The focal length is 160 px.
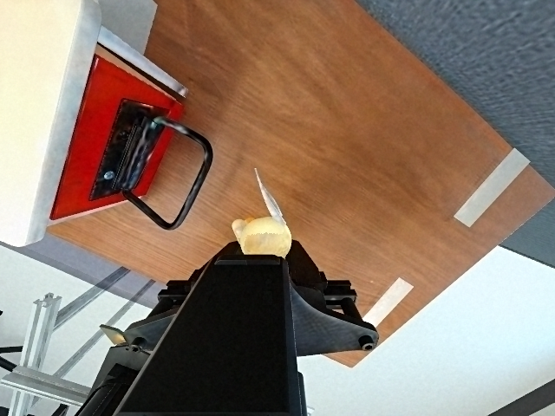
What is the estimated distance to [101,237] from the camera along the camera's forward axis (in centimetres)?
21.6

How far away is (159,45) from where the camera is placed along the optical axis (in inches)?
6.06

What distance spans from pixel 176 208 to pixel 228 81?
155mm

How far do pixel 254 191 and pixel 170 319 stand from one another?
0.150 meters

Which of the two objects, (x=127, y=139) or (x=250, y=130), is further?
(x=250, y=130)

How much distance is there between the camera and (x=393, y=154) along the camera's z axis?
0.184m

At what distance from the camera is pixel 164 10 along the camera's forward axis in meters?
0.146

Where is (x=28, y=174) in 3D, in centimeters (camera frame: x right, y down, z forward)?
(-13.8, -1.9, 9.0)

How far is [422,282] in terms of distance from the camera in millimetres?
239

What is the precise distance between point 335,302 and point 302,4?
0.784 ft

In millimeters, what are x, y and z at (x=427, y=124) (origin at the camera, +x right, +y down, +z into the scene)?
(161, -90, 175)

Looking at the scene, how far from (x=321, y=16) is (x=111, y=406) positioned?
51.2cm

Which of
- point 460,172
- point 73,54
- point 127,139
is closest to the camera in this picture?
point 73,54

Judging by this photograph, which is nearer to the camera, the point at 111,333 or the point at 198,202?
the point at 198,202

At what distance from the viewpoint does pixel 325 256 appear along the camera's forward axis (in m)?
0.225

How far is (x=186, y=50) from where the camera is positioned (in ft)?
0.509

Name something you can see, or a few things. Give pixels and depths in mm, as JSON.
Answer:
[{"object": "black drawer handle", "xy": [123, 149], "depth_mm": 132}, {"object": "yellow plush doll", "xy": [257, 241], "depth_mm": 91}]

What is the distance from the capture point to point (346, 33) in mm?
151
